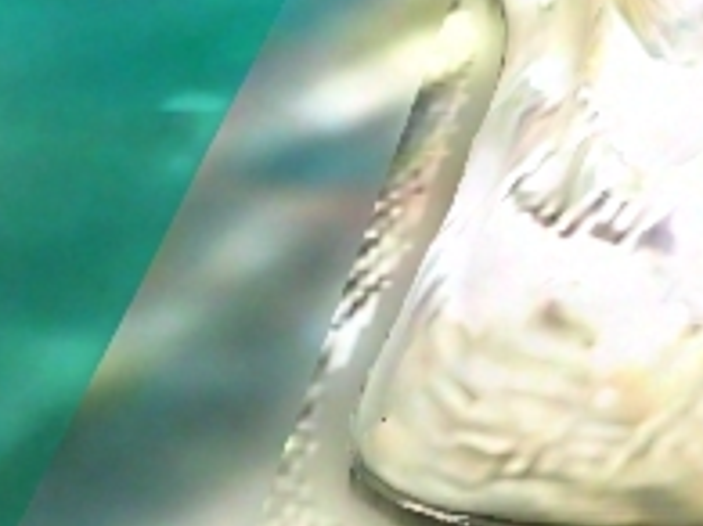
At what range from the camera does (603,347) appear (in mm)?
228

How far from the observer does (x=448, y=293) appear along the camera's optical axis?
24.5 centimetres

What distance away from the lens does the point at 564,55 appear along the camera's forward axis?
0.29m

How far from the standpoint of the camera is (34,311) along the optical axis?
300mm

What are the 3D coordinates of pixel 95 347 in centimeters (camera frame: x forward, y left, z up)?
(28.7, 5.5, -1.9)

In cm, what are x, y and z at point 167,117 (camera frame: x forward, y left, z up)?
(34.0, 4.6, 3.7)

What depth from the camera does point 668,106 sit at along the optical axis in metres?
0.28

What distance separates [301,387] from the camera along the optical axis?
26.4 cm

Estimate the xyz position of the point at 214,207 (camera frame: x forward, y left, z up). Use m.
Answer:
(0.310, 0.032, 0.013)

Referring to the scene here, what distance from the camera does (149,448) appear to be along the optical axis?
26.3 cm

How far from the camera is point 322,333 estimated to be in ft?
0.90

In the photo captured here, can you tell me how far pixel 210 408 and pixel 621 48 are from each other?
11.9cm

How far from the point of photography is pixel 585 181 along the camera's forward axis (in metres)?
0.25
